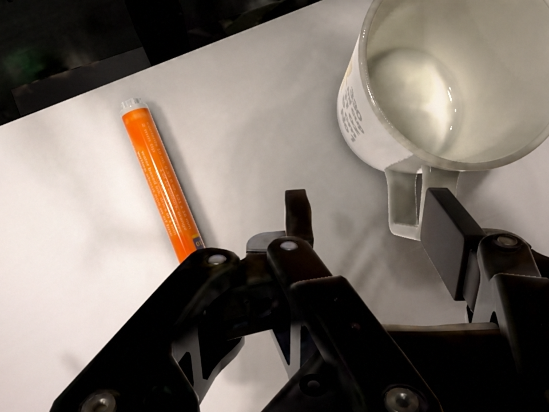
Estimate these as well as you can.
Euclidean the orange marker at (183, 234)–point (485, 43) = 7.4 inches.
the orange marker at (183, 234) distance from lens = 10.3 inches.
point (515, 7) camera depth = 8.8 inches.
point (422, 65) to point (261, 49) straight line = 3.8 inches.
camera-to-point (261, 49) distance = 11.4 inches.
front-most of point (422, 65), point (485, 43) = Point (485, 43).
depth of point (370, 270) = 11.2 inches.
